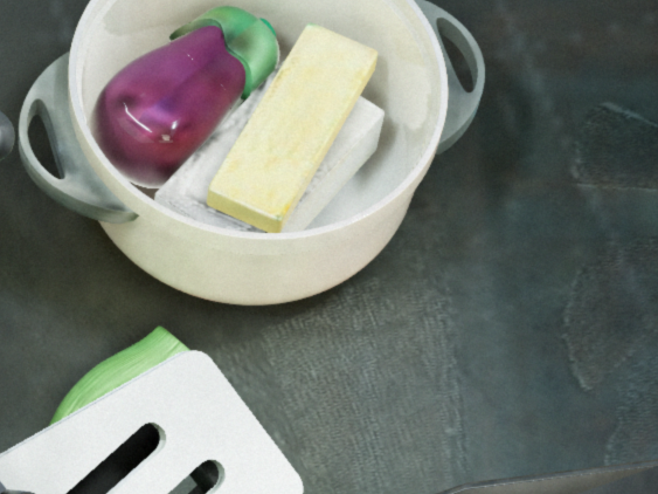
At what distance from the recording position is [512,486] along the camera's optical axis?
408 millimetres

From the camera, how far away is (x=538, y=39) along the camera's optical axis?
2.700 ft

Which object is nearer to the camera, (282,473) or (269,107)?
(282,473)

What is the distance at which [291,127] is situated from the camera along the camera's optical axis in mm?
748

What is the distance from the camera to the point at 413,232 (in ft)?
2.55

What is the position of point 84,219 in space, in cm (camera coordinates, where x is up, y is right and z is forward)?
(0.9, -7.7, 76.7)

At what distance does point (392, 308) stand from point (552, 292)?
0.05 m

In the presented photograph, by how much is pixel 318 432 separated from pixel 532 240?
0.329ft

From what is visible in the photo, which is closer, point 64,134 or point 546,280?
point 64,134

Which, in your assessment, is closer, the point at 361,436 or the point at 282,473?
the point at 282,473

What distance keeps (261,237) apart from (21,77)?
13.1 centimetres

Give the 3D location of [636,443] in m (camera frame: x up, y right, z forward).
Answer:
(-0.060, 0.094, 0.748)

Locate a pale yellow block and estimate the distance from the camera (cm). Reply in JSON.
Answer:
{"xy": [283, 186], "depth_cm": 73.5}

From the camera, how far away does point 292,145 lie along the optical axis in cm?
74.4

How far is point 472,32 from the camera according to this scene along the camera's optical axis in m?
0.82

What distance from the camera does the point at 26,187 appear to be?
77.0 centimetres

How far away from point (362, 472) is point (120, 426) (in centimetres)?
22.5

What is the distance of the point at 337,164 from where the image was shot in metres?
0.76
